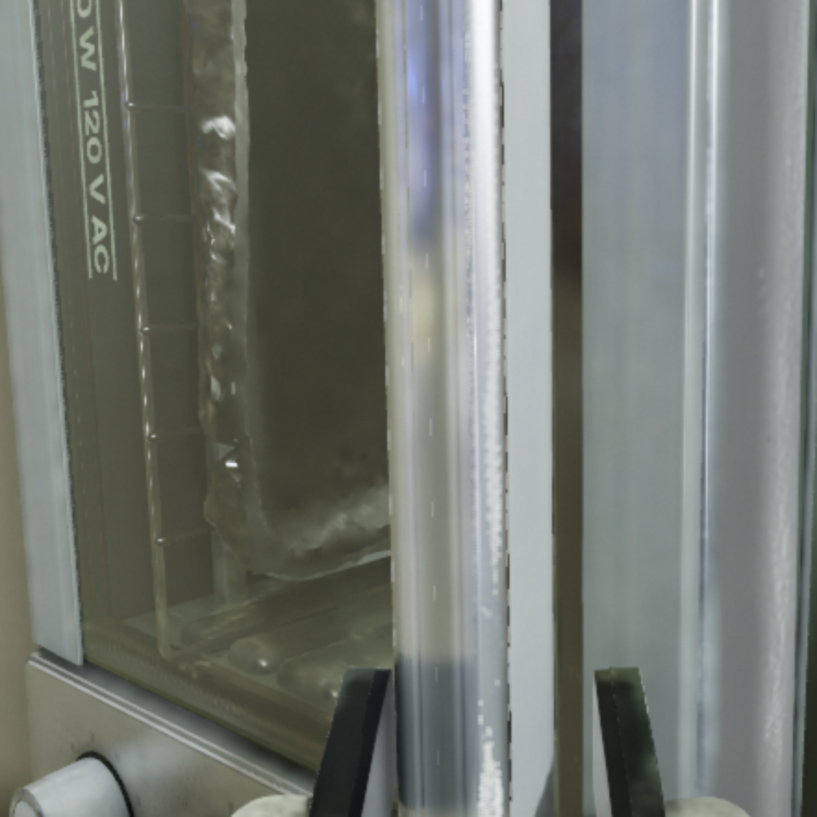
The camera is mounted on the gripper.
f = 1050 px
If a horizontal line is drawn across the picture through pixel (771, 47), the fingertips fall below it.
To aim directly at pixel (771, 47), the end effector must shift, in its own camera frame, up.
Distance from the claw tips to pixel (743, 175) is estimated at 0.099 m.
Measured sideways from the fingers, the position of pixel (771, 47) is 0.047 m to the right.
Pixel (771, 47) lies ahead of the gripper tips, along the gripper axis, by 0.050 m.
